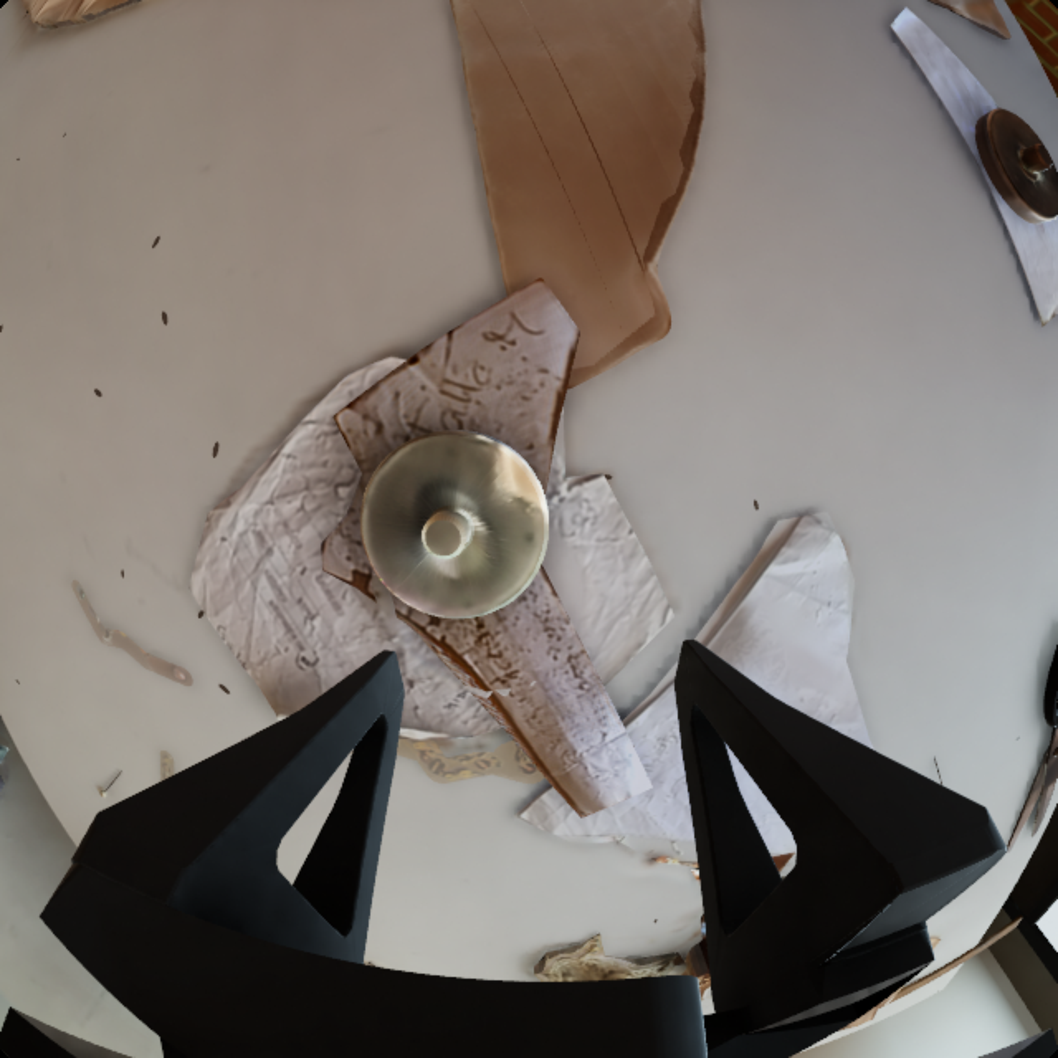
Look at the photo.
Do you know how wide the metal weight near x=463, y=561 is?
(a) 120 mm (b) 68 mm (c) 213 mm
(b)

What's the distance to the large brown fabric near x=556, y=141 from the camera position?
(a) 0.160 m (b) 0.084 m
(a)

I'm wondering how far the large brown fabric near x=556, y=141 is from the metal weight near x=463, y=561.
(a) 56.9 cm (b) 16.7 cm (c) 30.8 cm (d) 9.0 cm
(b)

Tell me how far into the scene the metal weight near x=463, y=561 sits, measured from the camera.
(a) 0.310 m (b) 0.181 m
(b)

